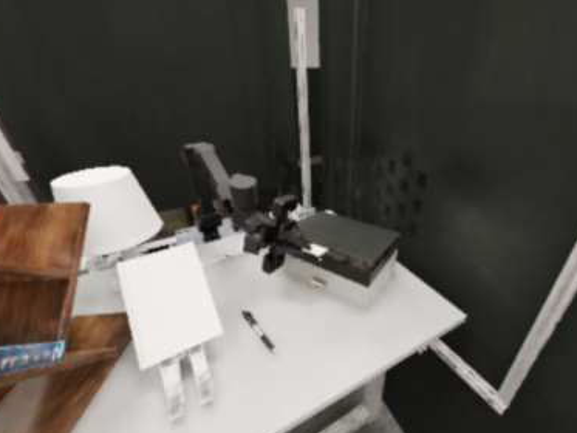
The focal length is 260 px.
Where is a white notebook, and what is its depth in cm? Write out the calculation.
Location: (178, 310)
Endpoints: (153, 253), (182, 352)
Apparent size = sqrt((182 - 153)^2 + (352 - 253)^2) = 103 px
Actual size ≈ 18.7 cm
Depth = focal length * actual size / apparent size = 260 * 18.7 / 103 = 47.2 cm
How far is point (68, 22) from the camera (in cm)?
109.3
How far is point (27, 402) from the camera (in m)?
0.430
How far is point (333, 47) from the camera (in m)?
1.188
